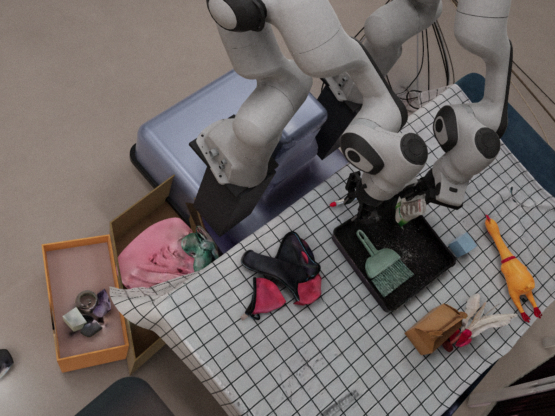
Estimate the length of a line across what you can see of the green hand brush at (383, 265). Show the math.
Physical span ≈ 19.5 cm
Opposite edges: (357, 231), (399, 286)
Apparent span = √((399 - 357)² + (286 - 231)²) = 69 px
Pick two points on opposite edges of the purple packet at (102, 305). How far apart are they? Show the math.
Physical span ≈ 8.2 cm
Opposite edges: (100, 317), (106, 291)
Apparent span = √((106 - 100)² + (317 - 291)²) = 27 px
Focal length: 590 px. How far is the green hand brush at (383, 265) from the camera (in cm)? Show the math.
Distance from the camera = focal length × physical span / apparent span = 590 × 19.5 / 69 = 166.7 cm
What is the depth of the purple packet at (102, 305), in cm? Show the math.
Distance from the camera = focal length × physical span / apparent span = 590 × 8.2 / 27 = 179.2 cm
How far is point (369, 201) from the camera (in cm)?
136.9
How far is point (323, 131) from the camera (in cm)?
206.9
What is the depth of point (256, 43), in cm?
122.4
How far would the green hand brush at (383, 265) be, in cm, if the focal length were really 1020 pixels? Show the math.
Distance from the camera = focal length × physical span / apparent span = 1020 × 19.5 / 69 = 288.3 cm
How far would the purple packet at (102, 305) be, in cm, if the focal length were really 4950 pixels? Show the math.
Distance from the camera = focal length × physical span / apparent span = 4950 × 8.2 / 27 = 1503.3 cm
